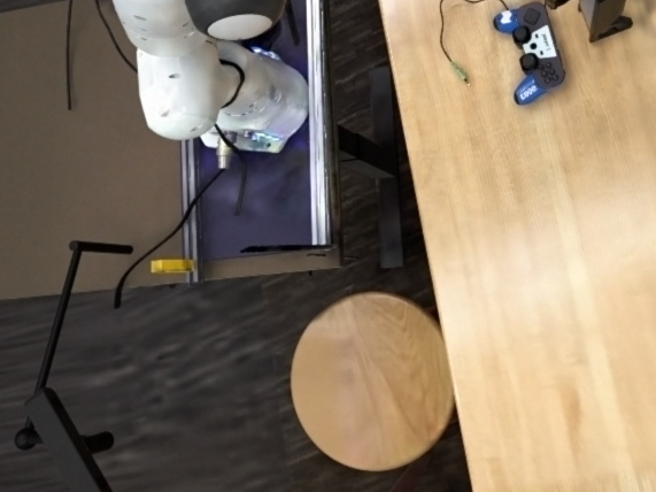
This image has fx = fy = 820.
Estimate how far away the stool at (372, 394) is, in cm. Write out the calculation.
Actual size ≈ 33.3 cm
Opposite edges: (353, 294), (387, 470)
Size in the image = √((387 - 353)² + (470 - 294)²) = 179 px
Distance = focal length · actual size / size in the image = 820 · 33.3 / 179 = 152.5 cm
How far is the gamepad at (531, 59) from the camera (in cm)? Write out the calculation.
Actual size ≈ 14.2 cm
Opposite edges: (517, 8), (542, 95)
Size in the image = √((542 - 517)² + (95 - 8)²) = 91 px
Distance = focal length · actual size / size in the image = 820 · 14.2 / 91 = 128.0 cm
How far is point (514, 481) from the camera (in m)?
1.18
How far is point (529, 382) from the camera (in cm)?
120.0
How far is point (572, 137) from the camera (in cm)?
124.6
